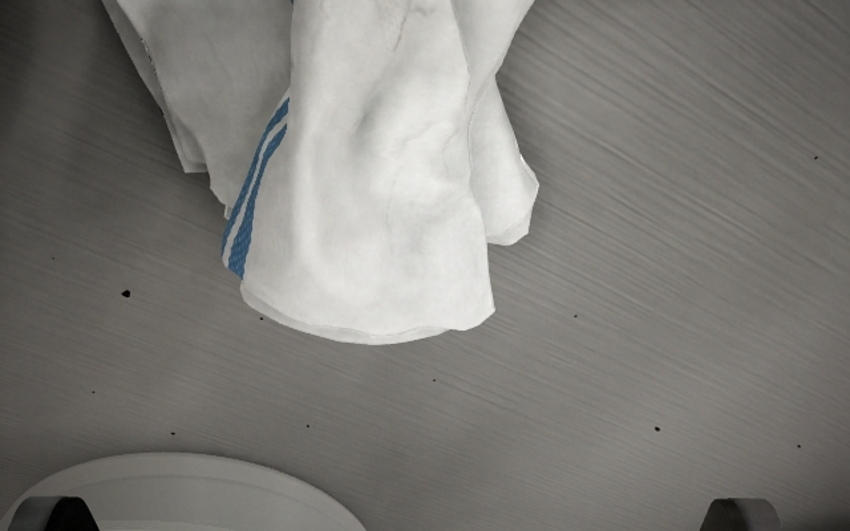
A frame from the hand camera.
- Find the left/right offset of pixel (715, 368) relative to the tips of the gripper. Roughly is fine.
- Right by 15 centimetres
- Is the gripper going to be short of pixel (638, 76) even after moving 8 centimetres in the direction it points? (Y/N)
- Y
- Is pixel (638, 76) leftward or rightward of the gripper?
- Right
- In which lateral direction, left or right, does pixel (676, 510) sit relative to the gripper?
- Right
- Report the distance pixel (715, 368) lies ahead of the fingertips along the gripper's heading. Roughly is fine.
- Approximately 19 centimetres
